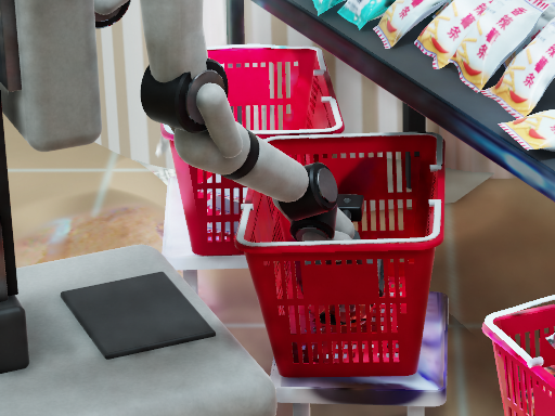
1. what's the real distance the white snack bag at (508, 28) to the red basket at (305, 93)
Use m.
Around 0.60 metres.
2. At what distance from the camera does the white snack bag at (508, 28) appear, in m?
2.52 metres, roughly.
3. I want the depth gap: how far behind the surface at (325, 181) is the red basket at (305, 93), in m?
Roughly 0.65 metres farther from the camera.
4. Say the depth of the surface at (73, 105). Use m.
It's roughly 2.28 metres from the lens.
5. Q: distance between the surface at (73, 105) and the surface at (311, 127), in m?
0.77 metres or so.
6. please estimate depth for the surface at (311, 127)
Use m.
The depth is 2.99 metres.
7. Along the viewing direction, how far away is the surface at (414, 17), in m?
Close to 2.68 metres.
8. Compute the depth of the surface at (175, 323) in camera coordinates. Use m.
Looks like 2.48 metres.
